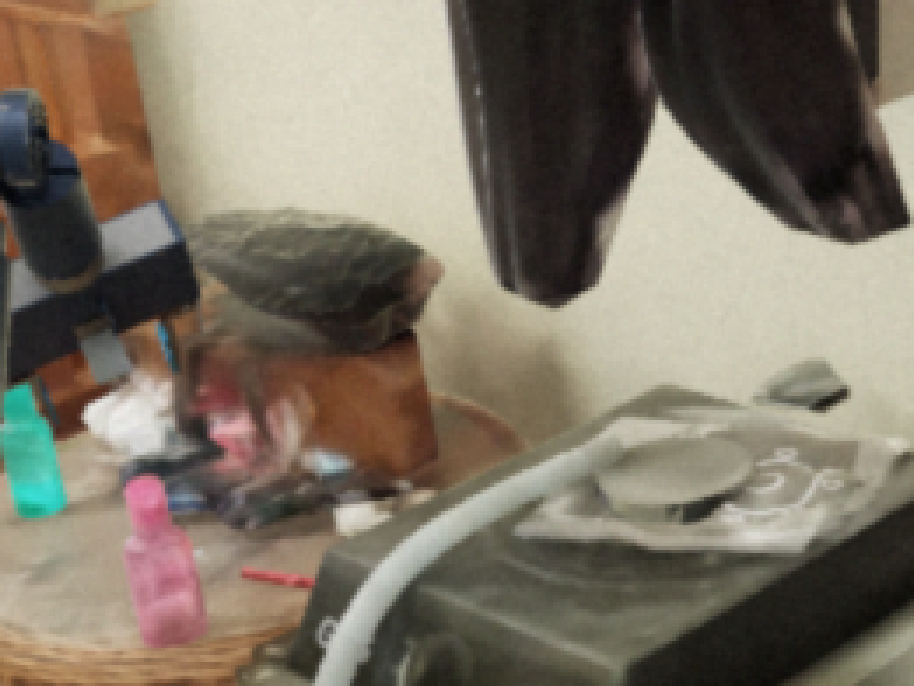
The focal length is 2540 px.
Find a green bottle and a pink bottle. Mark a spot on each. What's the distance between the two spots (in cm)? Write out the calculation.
Green bottle: at (15, 428), depth: about 215.3 cm
Pink bottle: at (176, 586), depth: about 189.4 cm
Gap in the image plane: about 19.2 cm
Depth gap = 215.3 - 189.4 = 25.9 cm
Distance = sqrt(gap in the image plane^2 + depth gap^2) = sqrt(19.2^2 + 25.9^2) = 32.2 cm
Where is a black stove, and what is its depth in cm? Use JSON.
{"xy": [576, 684], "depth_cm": 156.6}
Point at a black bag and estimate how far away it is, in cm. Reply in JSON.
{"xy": [327, 257], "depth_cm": 208.7}
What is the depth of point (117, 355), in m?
1.806
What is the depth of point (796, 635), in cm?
165.4
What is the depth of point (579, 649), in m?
1.580
